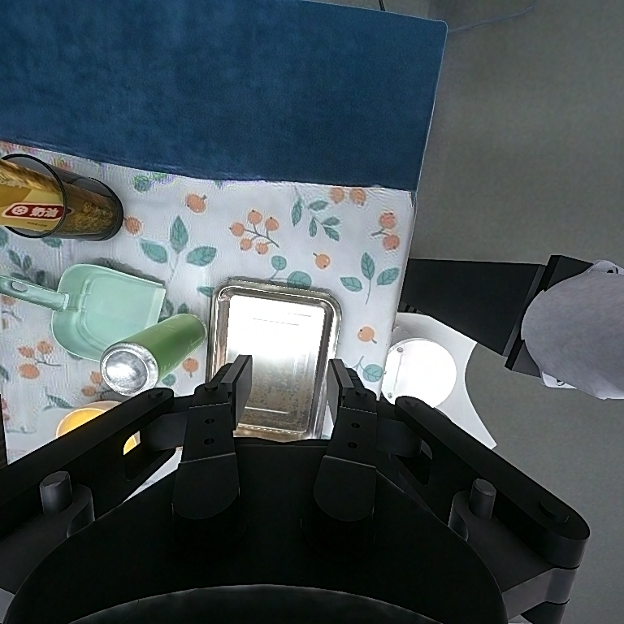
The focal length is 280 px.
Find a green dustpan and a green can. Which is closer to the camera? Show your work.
Green dustpan: pixel (95, 320), depth ≈ 40.7 cm
Green can: pixel (119, 364), depth ≈ 27.8 cm
Compare the depths: 27.8 < 40.7
Closer to the camera: green can
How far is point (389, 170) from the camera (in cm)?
36.3
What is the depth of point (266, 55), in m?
0.338
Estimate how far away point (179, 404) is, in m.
0.104
